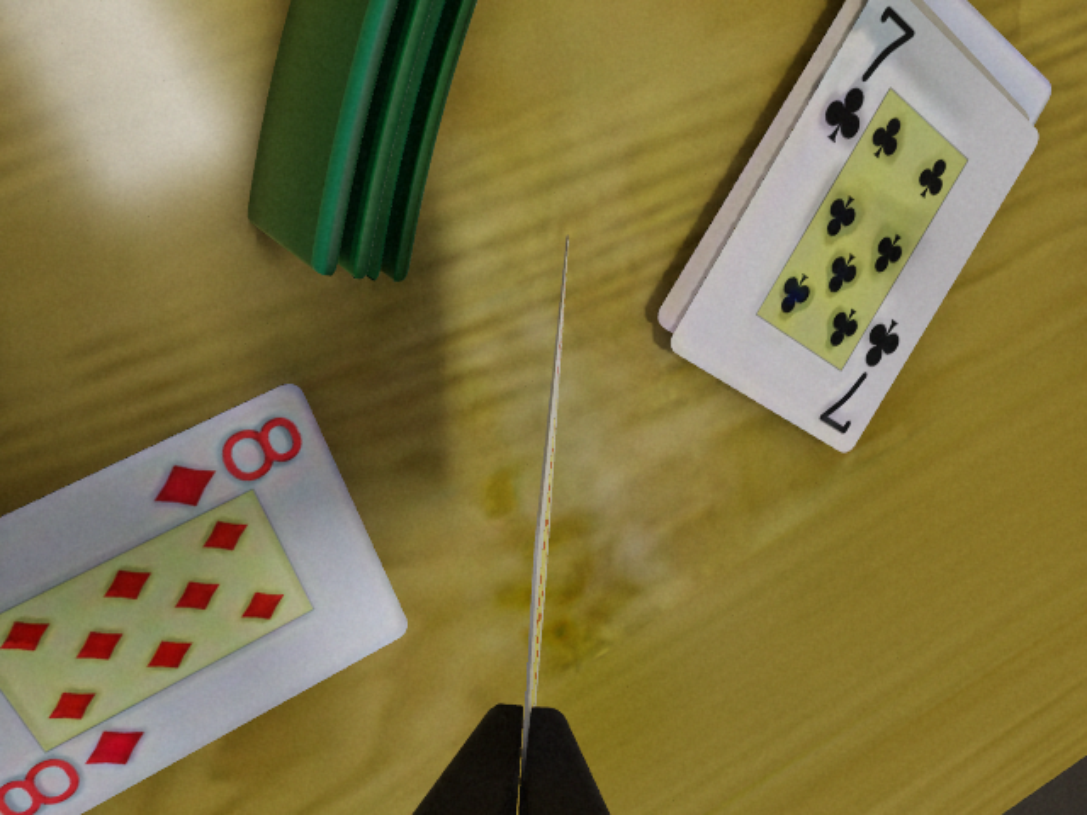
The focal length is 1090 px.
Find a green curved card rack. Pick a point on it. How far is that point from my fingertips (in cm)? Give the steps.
Where the fingertips would meet: at (524, 752), depth ≈ 11.5 cm
Green curved card rack: at (352, 94), depth ≈ 15.2 cm
Forward = object depth − fingertip depth = 15.2 − 11.5 = 3.7 cm
Right of the fingertips ≈ -2.4 cm
Down from the fingertips ≈ -8.0 cm
Straight-line distance = √(forward² + right² + down²) = √(3.7² + (-2.4)² + (-8.0)²) = 9.1 cm
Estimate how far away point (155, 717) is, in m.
0.213
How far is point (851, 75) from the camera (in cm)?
22.6
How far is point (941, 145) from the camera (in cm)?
24.3
